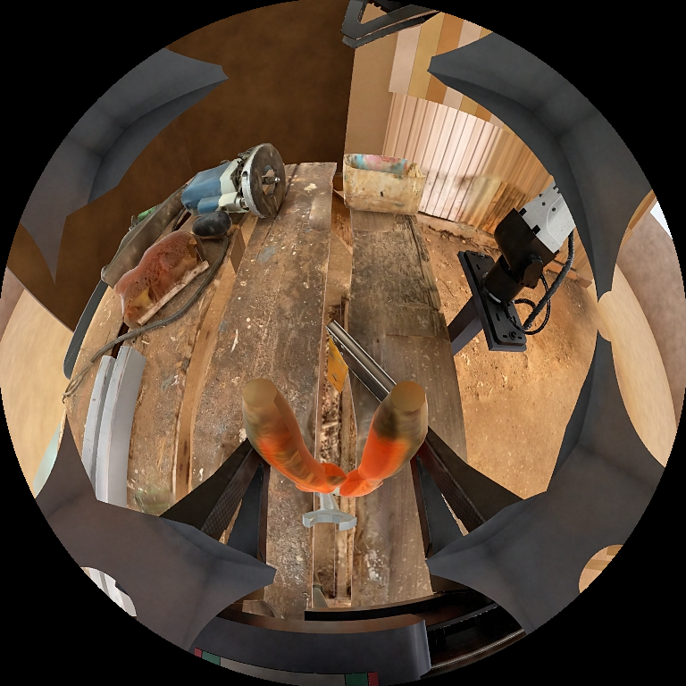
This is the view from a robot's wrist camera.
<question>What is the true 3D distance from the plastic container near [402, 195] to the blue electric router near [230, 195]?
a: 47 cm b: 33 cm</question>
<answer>b: 33 cm</answer>
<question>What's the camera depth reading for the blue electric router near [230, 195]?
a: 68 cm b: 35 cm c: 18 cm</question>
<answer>b: 35 cm</answer>
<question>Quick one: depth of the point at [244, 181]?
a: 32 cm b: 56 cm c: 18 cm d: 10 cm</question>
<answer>a: 32 cm</answer>
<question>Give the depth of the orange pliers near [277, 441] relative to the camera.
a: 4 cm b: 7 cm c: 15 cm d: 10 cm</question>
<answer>b: 7 cm</answer>
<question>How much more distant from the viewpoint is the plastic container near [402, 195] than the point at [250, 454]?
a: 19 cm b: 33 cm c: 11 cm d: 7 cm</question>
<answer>b: 33 cm</answer>
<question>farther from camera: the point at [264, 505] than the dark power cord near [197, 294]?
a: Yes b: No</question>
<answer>b: No</answer>
